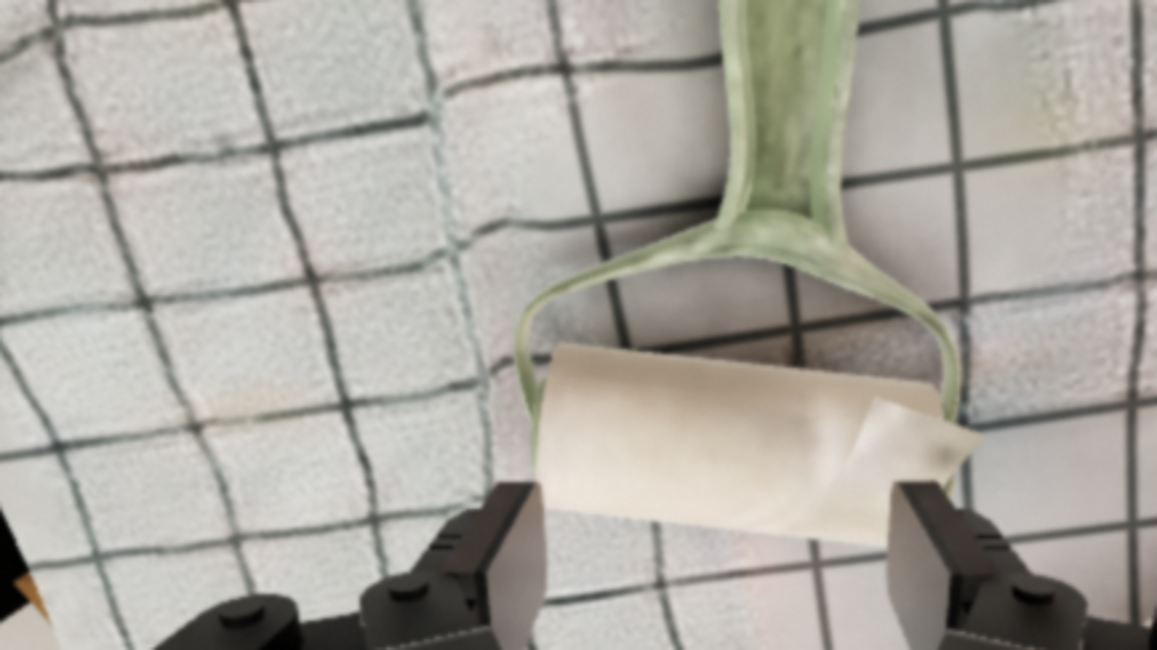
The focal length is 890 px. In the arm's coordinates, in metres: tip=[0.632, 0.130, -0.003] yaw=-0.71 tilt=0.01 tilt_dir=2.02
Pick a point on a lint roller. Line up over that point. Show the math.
Lint roller: pixel (742, 422)
Going straight down, the gripper lands at: (716, 422)
Offset right in the image ≈ 0.006 m
Offset up in the image ≈ 0.000 m
Image right, in the arm's axes = (cos(yaw), sin(yaw)) = (cos(-0.71), sin(-0.71)) = (0.758, -0.652)
Image up, in the arm's axes = (-sin(yaw), cos(yaw)) = (0.652, 0.758)
Move = offset right * image right + offset up * image up = 0.006 * (0.758, -0.652) + 0.000 * (0.652, 0.758) = (0.005, -0.004) m
Goal = tip + move = (0.632, 0.130) + (0.005, -0.004) = (0.637, 0.126) m
Distance to move = sqrt(0.005^2 + (-0.004)^2) = 0.006 m
Lined up before the move (within 0.02 m)? 0.006 < 0.02, so yes
